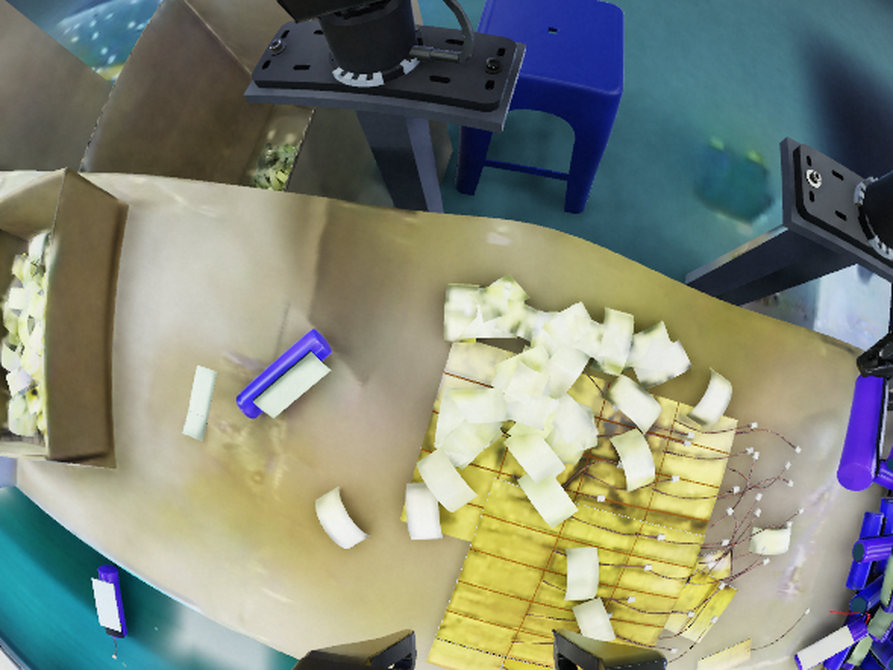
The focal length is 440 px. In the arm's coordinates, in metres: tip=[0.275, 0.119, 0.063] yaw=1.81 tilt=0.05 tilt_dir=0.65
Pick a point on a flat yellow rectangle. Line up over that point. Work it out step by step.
Flat yellow rectangle: pixel (725, 660)
Going straight down, the gripper lands at: (482, 573)
Offset right in the image: about 0.184 m
Offset up in the image: about -0.101 m
Image right, in the arm's axes = (cos(yaw), sin(yaw)) = (cos(1.81), sin(1.81)) = (-0.237, 0.972)
Image up, in the arm's axes = (-sin(yaw), cos(yaw)) = (-0.972, -0.237)
Move = offset right * image right + offset up * image up = 0.184 * (-0.237, 0.972) + (-0.101) * (-0.972, -0.237) = (0.055, 0.203) m
Target = tip + move = (0.275, 0.119) + (0.055, 0.203) = (0.330, 0.322) m
Distance to move = sqrt(0.055^2 + 0.203^2) = 0.210 m
Lined up before the move (within 0.02 m)? 0.210 >= 0.02, so no
